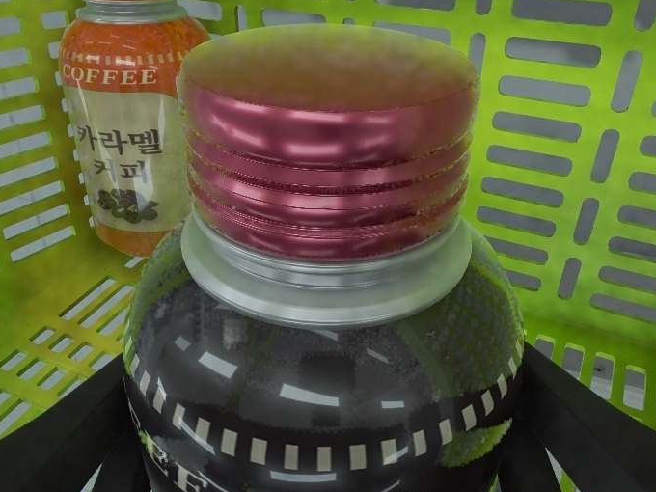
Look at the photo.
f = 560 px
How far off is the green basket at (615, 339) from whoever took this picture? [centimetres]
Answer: Looking through the camera, the green basket at (615, 339) is about 23.3 cm away.
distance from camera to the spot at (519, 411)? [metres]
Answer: The spot at (519, 411) appears at a camera distance of 0.095 m.
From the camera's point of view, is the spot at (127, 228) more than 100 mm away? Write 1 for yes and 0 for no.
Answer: 1
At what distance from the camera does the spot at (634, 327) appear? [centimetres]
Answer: The spot at (634, 327) lies at roughly 22.8 cm from the camera.
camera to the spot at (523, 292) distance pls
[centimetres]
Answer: The distance from the camera to the spot at (523, 292) is 24.5 cm.
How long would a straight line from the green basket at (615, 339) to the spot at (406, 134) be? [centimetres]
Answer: In the real scene, the green basket at (615, 339) and the spot at (406, 134) are separated by 21.6 cm, point to point.
